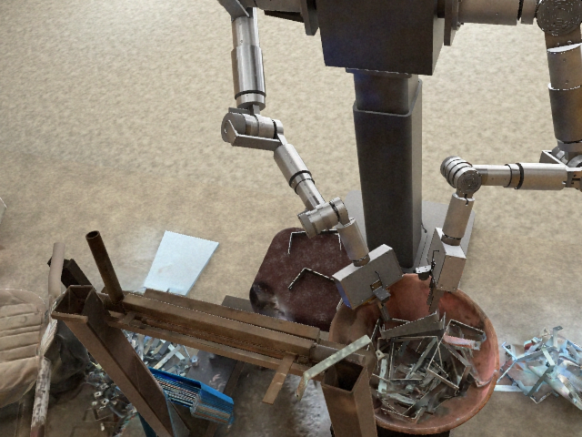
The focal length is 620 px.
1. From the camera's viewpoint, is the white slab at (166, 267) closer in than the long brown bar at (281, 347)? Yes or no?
No.
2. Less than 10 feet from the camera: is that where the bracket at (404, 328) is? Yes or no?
Yes.
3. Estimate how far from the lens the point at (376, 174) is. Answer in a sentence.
I'd say 6.0 feet.
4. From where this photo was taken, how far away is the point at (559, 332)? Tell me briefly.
Close to 6.4 feet.
